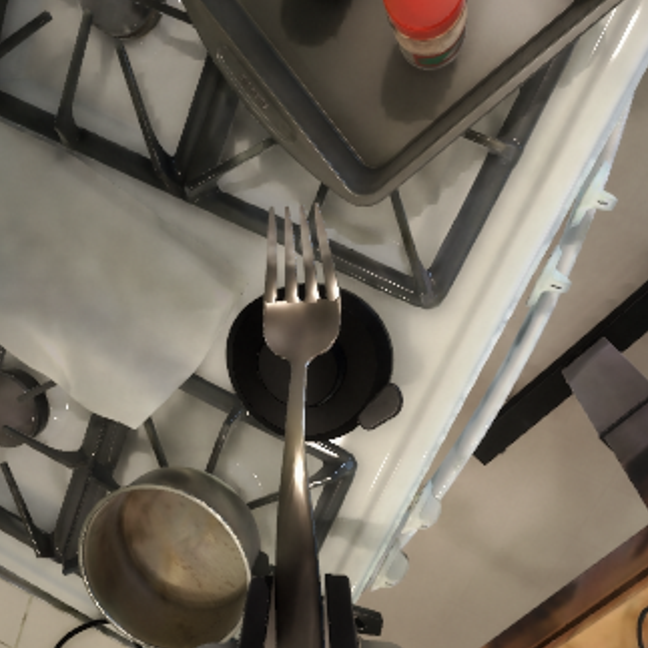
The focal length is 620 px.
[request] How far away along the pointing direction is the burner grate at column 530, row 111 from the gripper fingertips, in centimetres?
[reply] 30.3
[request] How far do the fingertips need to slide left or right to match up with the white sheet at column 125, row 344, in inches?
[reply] left 6.3
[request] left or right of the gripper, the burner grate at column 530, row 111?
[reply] right
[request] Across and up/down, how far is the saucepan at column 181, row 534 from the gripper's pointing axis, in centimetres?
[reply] left 11.5, down 17.1
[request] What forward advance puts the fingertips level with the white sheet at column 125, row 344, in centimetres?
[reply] 37.6
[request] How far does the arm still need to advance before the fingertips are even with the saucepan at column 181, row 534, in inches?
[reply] 14.5
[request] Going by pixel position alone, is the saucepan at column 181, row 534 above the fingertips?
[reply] yes
